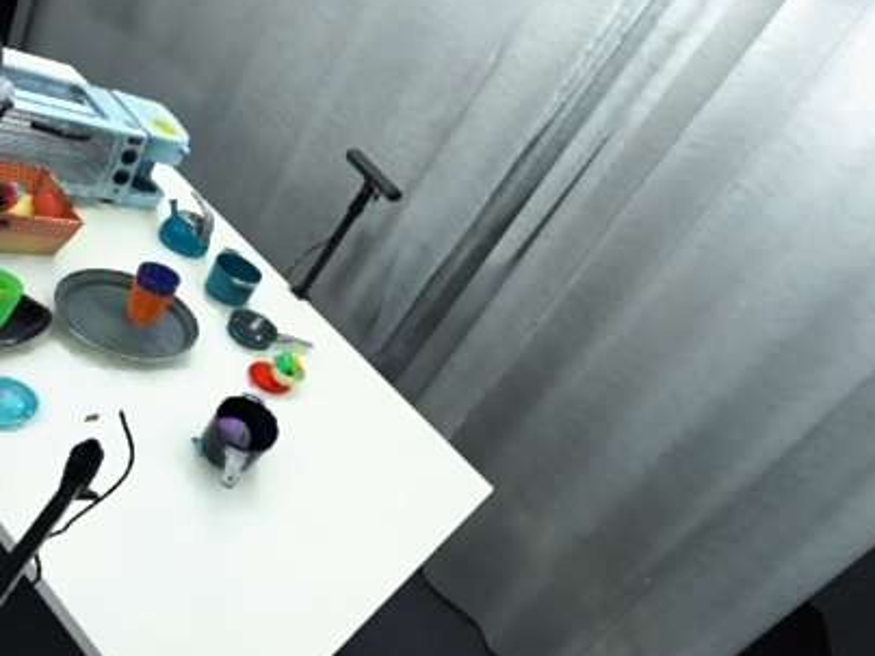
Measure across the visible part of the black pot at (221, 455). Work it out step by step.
Physical size ≈ 13.7 cm
Edge pixels: (210, 463), (266, 403)
Size in the image = √((266 − 210)² + (463 − 403)²) = 82 px
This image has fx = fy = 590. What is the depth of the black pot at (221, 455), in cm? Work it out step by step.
Depth = focal length × physical size / size in the image = 590 × 13.7 / 82 = 98.6 cm
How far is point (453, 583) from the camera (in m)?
2.134
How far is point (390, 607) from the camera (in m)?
2.020
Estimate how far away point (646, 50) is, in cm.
156.7
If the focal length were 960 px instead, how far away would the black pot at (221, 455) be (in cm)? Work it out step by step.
Depth = focal length × physical size / size in the image = 960 × 13.7 / 82 = 160.4 cm
